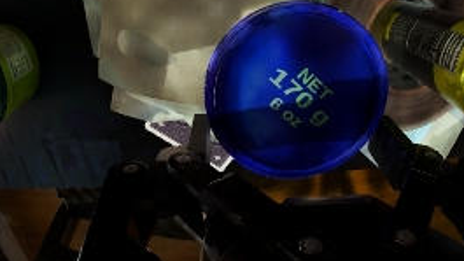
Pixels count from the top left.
Question: How wide is the blue round lid at x=267, y=70 where the fingers would close on it? In cm, please.
Answer: 8.5

Question: Could you estimate how far the blue round lid at x=267, y=70 is from the camera? In cm, please.
Answer: 14.3

